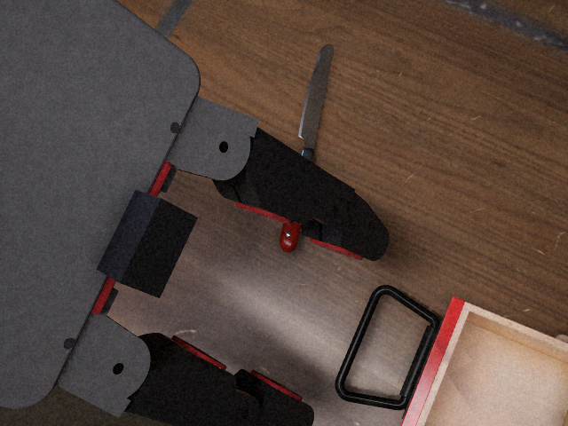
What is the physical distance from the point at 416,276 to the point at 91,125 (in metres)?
0.37

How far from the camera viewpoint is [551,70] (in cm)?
57.4

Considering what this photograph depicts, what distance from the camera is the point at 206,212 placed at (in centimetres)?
58.8

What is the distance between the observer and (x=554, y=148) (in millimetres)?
558

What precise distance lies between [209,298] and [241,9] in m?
0.30

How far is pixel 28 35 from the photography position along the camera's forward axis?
237 mm

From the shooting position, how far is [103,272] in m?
0.27

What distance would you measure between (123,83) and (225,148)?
0.07m

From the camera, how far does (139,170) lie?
0.916 feet

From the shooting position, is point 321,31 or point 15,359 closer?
point 15,359

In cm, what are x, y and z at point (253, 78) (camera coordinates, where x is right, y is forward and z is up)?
(-3.1, 61.1, 13.5)

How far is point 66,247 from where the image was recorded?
10.34 inches

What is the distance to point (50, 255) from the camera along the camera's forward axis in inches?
10.18

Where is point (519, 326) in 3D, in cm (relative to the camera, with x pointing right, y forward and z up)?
(17.1, 44.1, -8.2)

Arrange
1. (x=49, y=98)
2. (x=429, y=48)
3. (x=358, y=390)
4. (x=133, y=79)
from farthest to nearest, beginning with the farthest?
1. (x=429, y=48)
2. (x=358, y=390)
3. (x=133, y=79)
4. (x=49, y=98)

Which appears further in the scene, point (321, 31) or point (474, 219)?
point (321, 31)

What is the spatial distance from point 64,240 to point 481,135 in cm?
42.5
